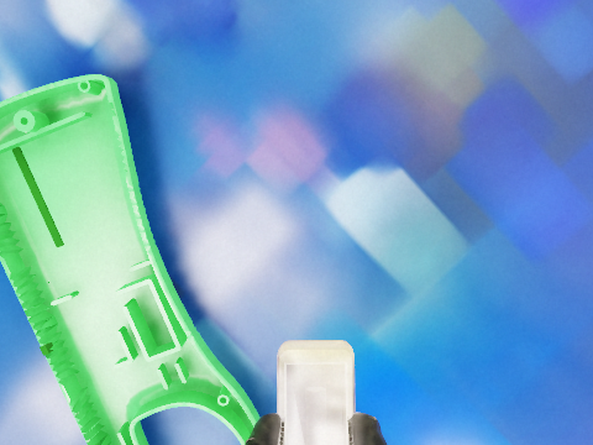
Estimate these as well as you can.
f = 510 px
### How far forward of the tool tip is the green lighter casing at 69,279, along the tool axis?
0.043 m

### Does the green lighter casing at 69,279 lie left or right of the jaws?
left

